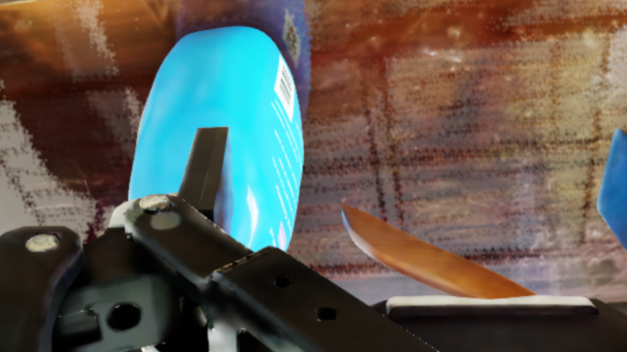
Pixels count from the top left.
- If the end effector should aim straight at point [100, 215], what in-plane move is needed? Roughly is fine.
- 18 centimetres to the left and 21 centimetres down to line up with point [100, 215].
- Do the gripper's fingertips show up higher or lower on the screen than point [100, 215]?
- The gripper's fingertips are higher in the 2D image.
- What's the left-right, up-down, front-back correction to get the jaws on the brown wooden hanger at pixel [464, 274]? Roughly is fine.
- Roughly 6 centimetres to the right, 15 centimetres down and 15 centimetres forward.
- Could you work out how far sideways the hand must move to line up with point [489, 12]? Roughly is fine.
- For point [489, 12]: 9 centimetres to the right.
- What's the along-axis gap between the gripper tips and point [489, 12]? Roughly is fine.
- Looks like 26 centimetres.
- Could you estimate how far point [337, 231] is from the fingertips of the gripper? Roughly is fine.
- 39 centimetres in a straight line.
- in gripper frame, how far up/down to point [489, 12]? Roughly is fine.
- The up/down move of the end effector in its own frame that lines it up with point [489, 12] is 4 centimetres down.
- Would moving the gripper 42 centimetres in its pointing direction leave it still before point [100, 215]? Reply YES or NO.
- NO
